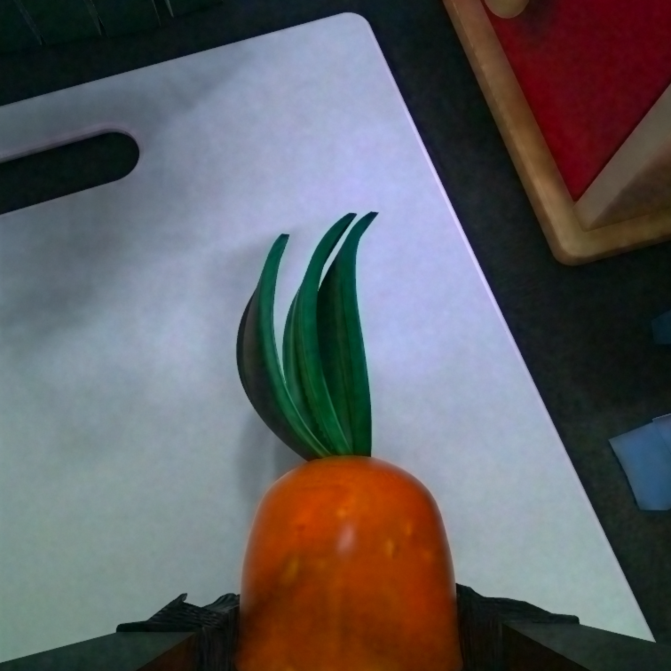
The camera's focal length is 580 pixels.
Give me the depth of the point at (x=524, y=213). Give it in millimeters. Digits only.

207

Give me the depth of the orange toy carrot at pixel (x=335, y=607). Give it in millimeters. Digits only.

88

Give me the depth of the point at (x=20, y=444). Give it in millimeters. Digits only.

177

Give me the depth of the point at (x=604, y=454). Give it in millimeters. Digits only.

183

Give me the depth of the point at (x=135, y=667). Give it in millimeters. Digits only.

68

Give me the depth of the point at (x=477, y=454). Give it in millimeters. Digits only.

177

